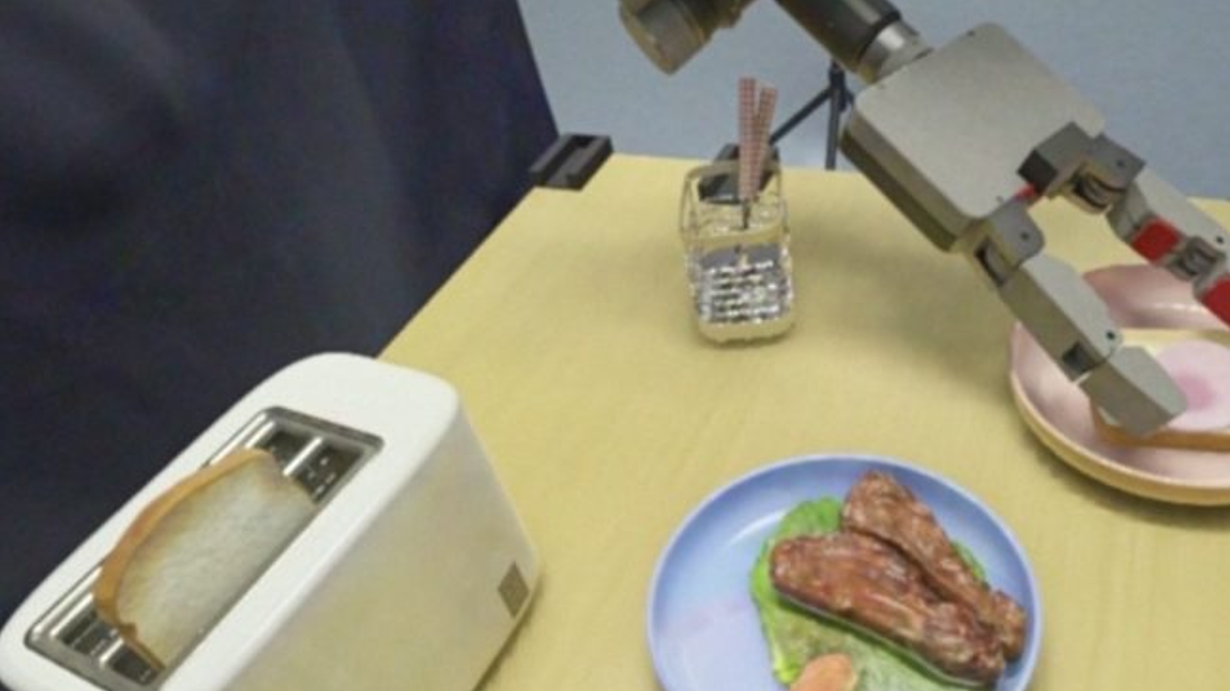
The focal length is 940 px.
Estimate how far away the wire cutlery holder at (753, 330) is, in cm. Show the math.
True size ≈ 7.7 cm
Opposite edges: (685, 256), (790, 245)
Apparent size = √((790 - 685)² + (256 - 245)²) = 106 px
Depth = focal length · true size / apparent size = 940 · 7.7 / 106 = 68.3 cm
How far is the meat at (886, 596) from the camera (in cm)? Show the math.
True size ≈ 13.6 cm
Opposite edges: (779, 541), (1003, 656)
Apparent size = √((1003 - 779)² + (656 - 541)²) = 252 px
Depth = focal length · true size / apparent size = 940 · 13.6 / 252 = 50.7 cm
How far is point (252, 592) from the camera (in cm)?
40.9
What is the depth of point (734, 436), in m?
0.657
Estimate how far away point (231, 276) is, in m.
1.288
